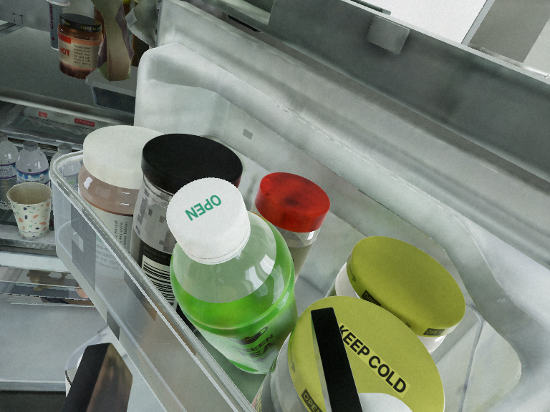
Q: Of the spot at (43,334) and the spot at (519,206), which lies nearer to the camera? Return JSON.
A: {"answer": "spot at (519,206)"}
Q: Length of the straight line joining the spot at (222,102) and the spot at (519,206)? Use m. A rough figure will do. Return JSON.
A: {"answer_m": 0.31}
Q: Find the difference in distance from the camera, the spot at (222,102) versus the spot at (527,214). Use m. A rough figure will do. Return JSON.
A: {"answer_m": 0.21}
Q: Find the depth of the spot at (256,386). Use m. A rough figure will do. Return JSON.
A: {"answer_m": 0.29}
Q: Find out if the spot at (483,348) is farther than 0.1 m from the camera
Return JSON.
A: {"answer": true}
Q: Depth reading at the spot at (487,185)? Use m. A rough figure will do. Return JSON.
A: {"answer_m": 0.19}
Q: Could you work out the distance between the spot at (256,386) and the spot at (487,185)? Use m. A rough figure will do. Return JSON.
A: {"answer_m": 0.23}
